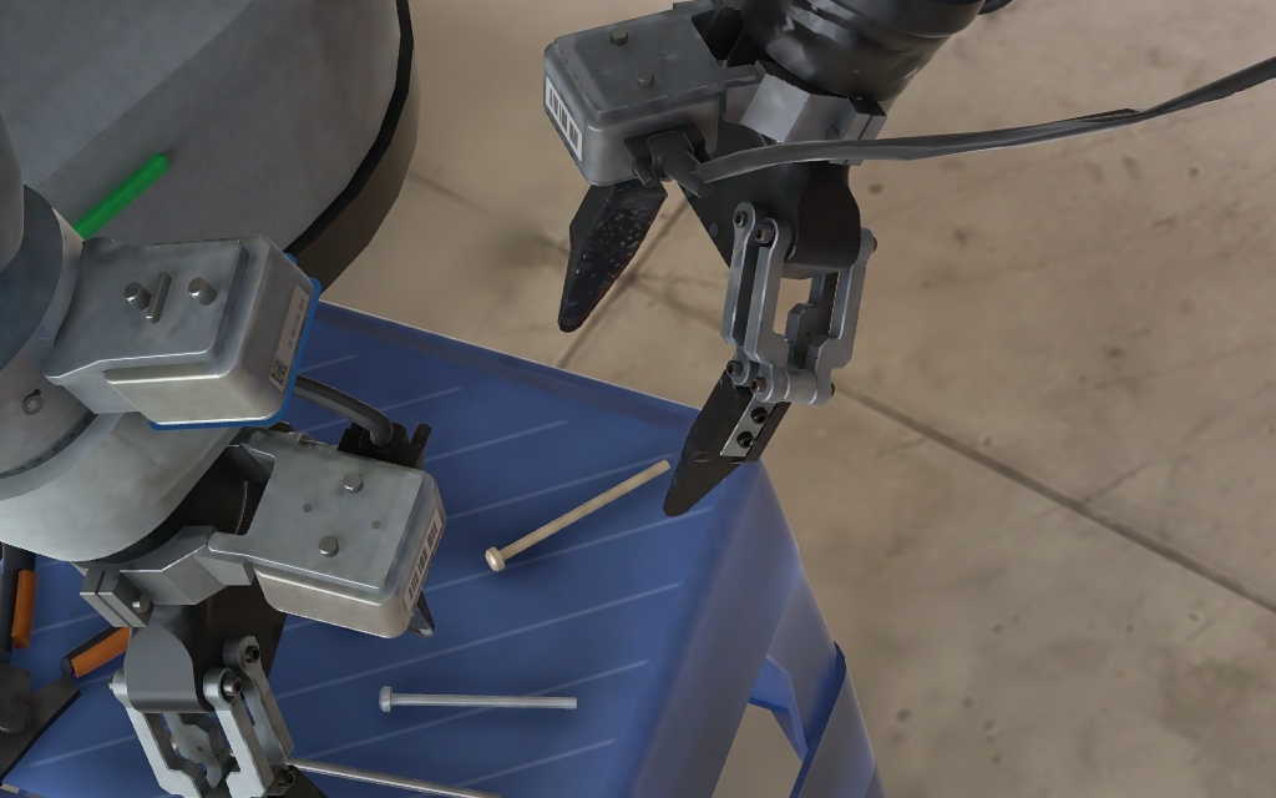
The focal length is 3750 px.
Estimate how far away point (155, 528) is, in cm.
101.0
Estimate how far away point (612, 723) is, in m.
1.22
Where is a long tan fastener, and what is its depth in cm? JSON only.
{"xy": [537, 536], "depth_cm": 125.0}
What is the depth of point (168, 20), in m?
1.52
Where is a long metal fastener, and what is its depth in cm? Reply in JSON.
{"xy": [403, 783], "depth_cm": 120.4}
